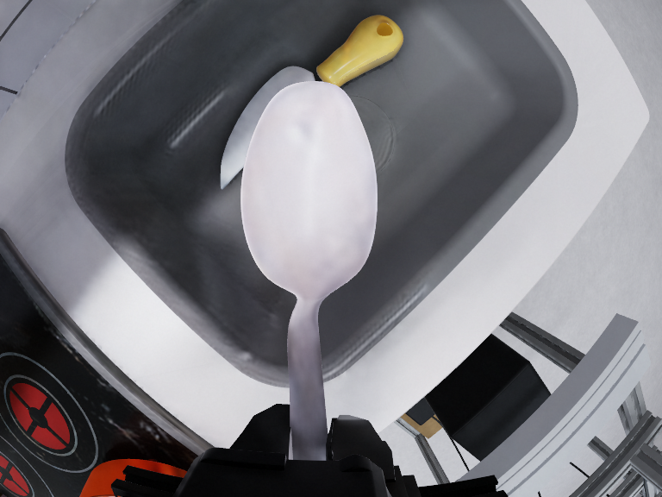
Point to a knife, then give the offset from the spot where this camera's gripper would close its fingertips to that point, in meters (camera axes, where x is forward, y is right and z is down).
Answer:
(366, 50), offset (0.053, 0.025, -0.168)

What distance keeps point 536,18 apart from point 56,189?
10.66 inches

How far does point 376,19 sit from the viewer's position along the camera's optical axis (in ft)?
0.51

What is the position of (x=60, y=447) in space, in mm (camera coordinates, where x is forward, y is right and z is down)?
(141, -170, 125)

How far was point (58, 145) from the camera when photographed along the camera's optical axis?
12.3 cm

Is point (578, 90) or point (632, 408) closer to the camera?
point (578, 90)

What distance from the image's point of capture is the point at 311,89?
8.1 cm

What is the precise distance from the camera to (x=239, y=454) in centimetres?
4.2

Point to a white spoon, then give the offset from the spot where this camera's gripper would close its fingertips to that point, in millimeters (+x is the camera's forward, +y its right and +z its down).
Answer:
(303, 157), offset (-16, -1, -88)

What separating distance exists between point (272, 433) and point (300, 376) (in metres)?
0.02

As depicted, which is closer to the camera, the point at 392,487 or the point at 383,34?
the point at 392,487

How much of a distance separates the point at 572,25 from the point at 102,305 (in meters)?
0.31

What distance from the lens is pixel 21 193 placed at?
0.12 meters

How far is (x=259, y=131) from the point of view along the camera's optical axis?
0.08 metres

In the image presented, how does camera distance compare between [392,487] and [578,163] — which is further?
[578,163]

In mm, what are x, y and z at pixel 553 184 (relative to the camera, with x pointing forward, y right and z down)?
(155, 120, -35)

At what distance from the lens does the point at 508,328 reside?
1.204 ft

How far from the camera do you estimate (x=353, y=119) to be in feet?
0.27

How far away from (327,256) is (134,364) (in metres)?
0.12
